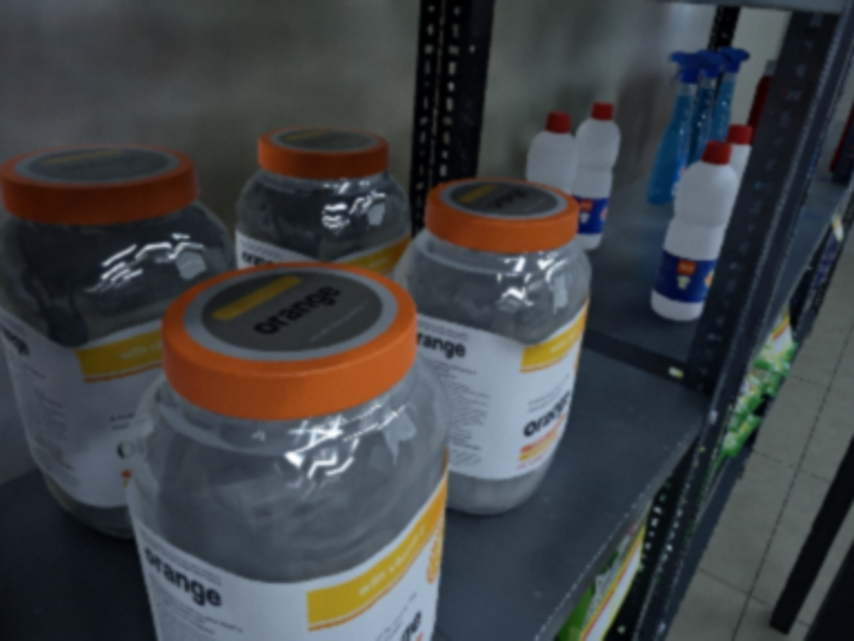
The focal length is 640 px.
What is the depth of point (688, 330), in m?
0.778
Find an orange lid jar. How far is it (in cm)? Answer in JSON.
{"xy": [279, 524], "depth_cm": 23.0}
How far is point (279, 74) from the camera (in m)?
0.993
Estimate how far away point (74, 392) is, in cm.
37.6
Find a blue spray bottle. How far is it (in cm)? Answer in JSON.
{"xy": [672, 170], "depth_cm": 121.4}
